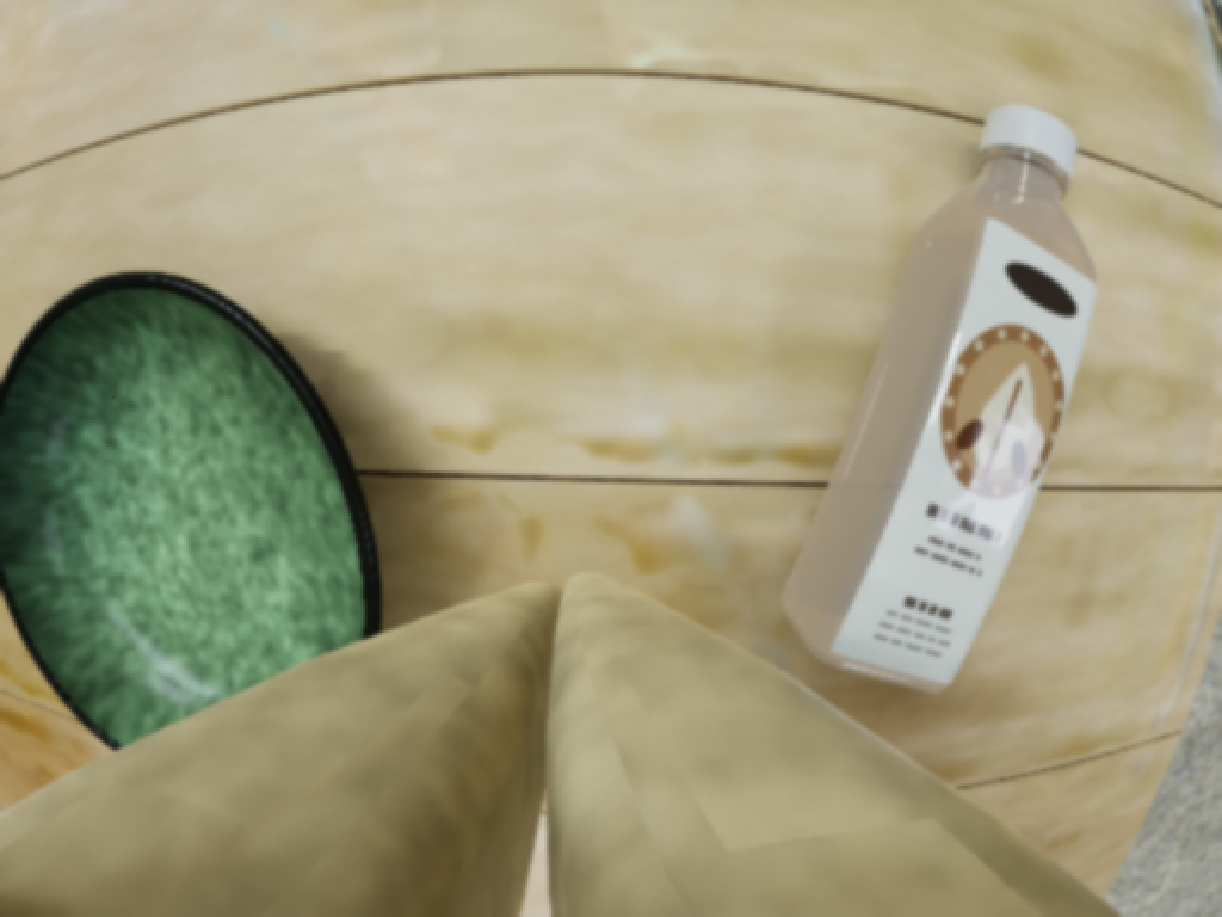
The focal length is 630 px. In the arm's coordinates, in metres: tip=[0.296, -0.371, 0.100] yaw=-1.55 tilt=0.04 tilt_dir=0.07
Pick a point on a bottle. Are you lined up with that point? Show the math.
Bottle: pixel (905, 576)
Where the gripper would land: (590, 470)
Error right in the image ≈ 0.095 m
Error up in the image ≈ -0.023 m
Image right, in the arm's axes = (cos(yaw), sin(yaw)) = (cos(-1.55), sin(-1.55)) = (0.021, -1.000)
Image up, in the arm's axes = (-sin(yaw), cos(yaw)) = (1.000, 0.021)
Move = error right × image right + error up × image up = 0.095 × (0.021, -1.000) + (-0.023) × (1.000, 0.021) = (-0.021, -0.095) m
Target = tip + move = (0.296, -0.371) + (-0.021, -0.095) = (0.275, -0.466) m
Length of the move = √((-0.021)² + (-0.095)²) = 0.097 m
Lined up (within 0.02 m)? 0.097 ≥ 0.02, so no
